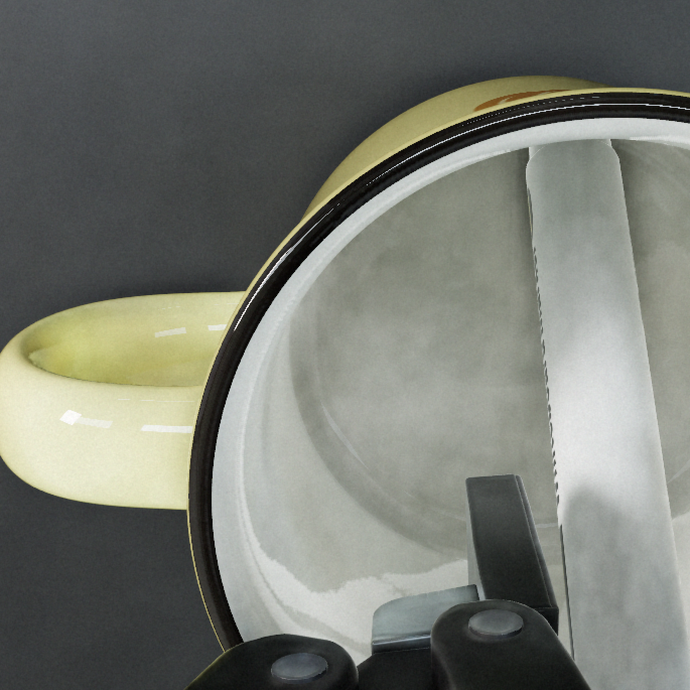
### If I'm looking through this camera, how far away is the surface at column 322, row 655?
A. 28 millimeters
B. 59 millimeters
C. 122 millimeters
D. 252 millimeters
C

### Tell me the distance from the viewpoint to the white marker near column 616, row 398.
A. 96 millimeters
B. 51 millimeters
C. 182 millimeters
C

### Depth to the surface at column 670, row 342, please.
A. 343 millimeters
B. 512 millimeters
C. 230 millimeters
C

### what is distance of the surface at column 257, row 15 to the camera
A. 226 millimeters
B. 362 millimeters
A

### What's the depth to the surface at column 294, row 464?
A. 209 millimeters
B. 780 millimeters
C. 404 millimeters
A

